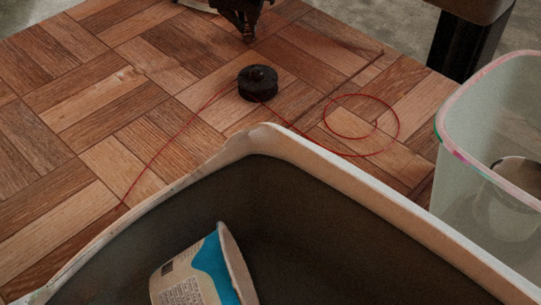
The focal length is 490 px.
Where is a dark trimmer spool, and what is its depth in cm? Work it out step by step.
Pixel: (253, 84)
Endpoints: (238, 83), (277, 83)
Apparent size = 277 - 238 = 39 px
Physical size: about 5.3 cm
Distance from the camera = focal length * physical size / apparent size = 490 * 5.3 / 39 = 66.6 cm
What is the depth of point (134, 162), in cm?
60.4
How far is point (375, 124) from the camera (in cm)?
64.1
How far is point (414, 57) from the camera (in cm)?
221.6
